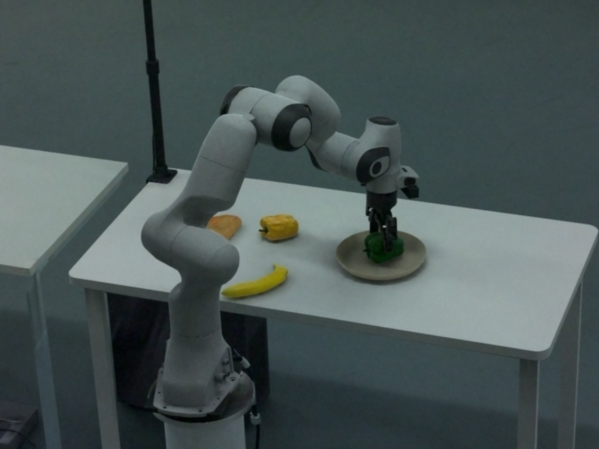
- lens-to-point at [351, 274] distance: 4.31 m
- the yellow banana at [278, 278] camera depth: 4.26 m
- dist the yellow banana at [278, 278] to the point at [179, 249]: 0.56 m
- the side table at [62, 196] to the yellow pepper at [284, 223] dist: 0.72 m
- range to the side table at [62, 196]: 4.83 m
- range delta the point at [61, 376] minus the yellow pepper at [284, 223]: 0.96 m
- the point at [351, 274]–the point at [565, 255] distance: 0.53 m
